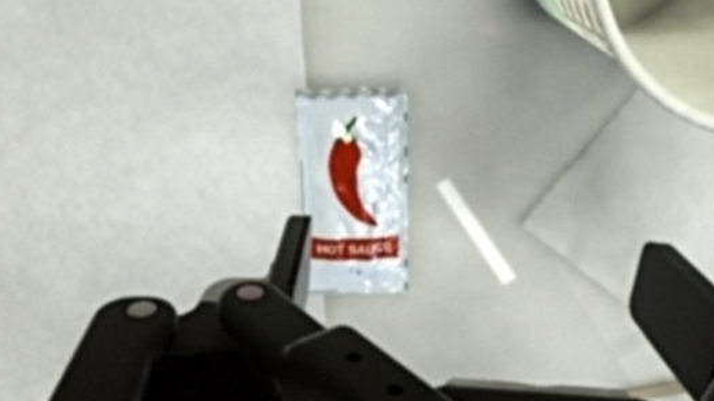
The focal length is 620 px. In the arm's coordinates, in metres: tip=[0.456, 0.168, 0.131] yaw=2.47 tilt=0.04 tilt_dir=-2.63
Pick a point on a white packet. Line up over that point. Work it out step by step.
White packet: at (346, 196)
Where the gripper would land: (434, 160)
Offset right in the picture ~ -0.035 m
Offset up in the picture ~ -0.017 m
Picture right, in the arm's axes = (cos(yaw), sin(yaw)) = (cos(2.47), sin(2.47)) = (-0.783, 0.622)
Picture up, in the arm's axes = (-sin(yaw), cos(yaw)) = (-0.622, -0.783)
Move = offset right * picture right + offset up * picture up = -0.035 * (-0.783, 0.622) + (-0.017) * (-0.622, -0.783) = (0.038, -0.008) m
Target = tip + move = (0.456, 0.168) + (0.038, -0.008) = (0.494, 0.160) m
Length of the move = sqrt(0.038**2 + (-0.008)**2) = 0.039 m
Lined up before the move (within 0.02 m)? 0.039 >= 0.02, so no
